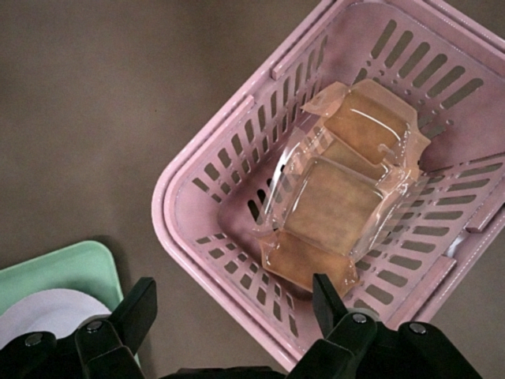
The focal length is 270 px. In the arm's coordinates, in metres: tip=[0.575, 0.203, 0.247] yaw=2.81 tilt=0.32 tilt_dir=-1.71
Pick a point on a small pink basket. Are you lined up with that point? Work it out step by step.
Small pink basket: at (173, 209)
Where the gripper would land: (253, 256)
Error right in the picture ≈ -0.051 m
Error up in the picture ≈ 0.047 m
Picture right, in the arm's axes = (cos(yaw), sin(yaw)) = (cos(2.81), sin(2.81)) = (-0.946, 0.326)
Picture up, in the arm's axes = (-sin(yaw), cos(yaw)) = (-0.326, -0.946)
Move = error right × picture right + error up × picture up = -0.051 × (-0.946, 0.326) + 0.047 × (-0.326, -0.946) = (0.033, -0.061) m
Goal = tip + move = (0.575, 0.203) + (0.033, -0.061) = (0.608, 0.142) m
Length of the move = √(0.033² + (-0.061)²) = 0.069 m
Lined up (within 0.02 m)? 0.069 ≥ 0.02, so no
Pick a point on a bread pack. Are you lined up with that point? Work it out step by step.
Bread pack: at (378, 129)
Where the gripper would land: (253, 256)
Error right in the picture ≈ 0.123 m
Error up in the picture ≈ 0.119 m
Picture right, in the arm's axes = (cos(yaw), sin(yaw)) = (cos(2.81), sin(2.81)) = (-0.946, 0.326)
Picture up, in the arm's axes = (-sin(yaw), cos(yaw)) = (-0.326, -0.946)
Move = error right × picture right + error up × picture up = 0.123 × (-0.946, 0.326) + 0.119 × (-0.326, -0.946) = (-0.155, -0.072) m
Goal = tip + move = (0.575, 0.203) + (-0.155, -0.072) = (0.420, 0.131) m
Length of the move = √((-0.155)² + (-0.072)²) = 0.171 m
Lined up (within 0.02 m)? 0.171 ≥ 0.02, so no
